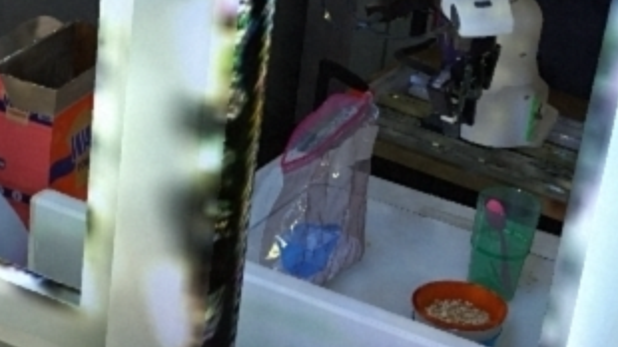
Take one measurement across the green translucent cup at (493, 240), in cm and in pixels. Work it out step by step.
Physical size ≈ 7.7 cm
Edge pixels: (472, 234), (529, 250)
Size in pixels = sqrt((529 - 472)^2 + (250 - 234)^2) = 59 px
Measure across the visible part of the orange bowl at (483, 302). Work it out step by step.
Physical size ≈ 12.1 cm
Edge pixels: (412, 306), (507, 306)
Size in pixels = 507 - 412 = 95 px
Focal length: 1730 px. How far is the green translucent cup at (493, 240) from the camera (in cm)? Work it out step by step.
Depth = focal length * physical size / size in pixels = 1730 * 7.7 / 59 = 225.8 cm
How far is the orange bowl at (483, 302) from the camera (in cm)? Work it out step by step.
Depth = focal length * physical size / size in pixels = 1730 * 12.1 / 95 = 220.3 cm
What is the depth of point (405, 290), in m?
2.28
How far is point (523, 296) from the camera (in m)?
2.31
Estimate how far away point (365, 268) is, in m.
2.32
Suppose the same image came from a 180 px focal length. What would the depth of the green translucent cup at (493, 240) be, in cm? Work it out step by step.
Depth = focal length * physical size / size in pixels = 180 * 7.7 / 59 = 23.5 cm
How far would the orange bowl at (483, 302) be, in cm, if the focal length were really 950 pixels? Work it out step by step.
Depth = focal length * physical size / size in pixels = 950 * 12.1 / 95 = 121.0 cm
